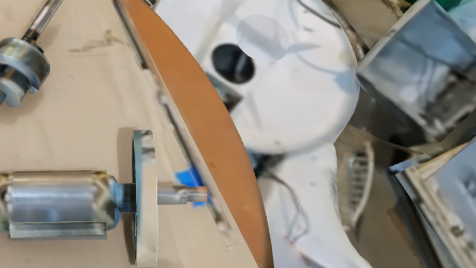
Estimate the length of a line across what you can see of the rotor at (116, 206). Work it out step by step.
Real size ≈ 11.0 cm
Edge pixels: (10, 240), (185, 185)
Apparent size = sqrt((185 - 10)^2 + (240 - 185)^2) = 183 px
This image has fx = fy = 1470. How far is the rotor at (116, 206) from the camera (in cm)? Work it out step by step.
Distance from the camera = focal length * real size / apparent size = 1470 * 11.0 / 183 = 88.4 cm
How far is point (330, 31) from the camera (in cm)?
179.8
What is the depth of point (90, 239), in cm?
88.3
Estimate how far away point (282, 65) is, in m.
1.731
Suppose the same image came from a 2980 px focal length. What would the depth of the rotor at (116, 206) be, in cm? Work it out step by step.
Distance from the camera = focal length * real size / apparent size = 2980 * 11.0 / 183 = 179.1 cm
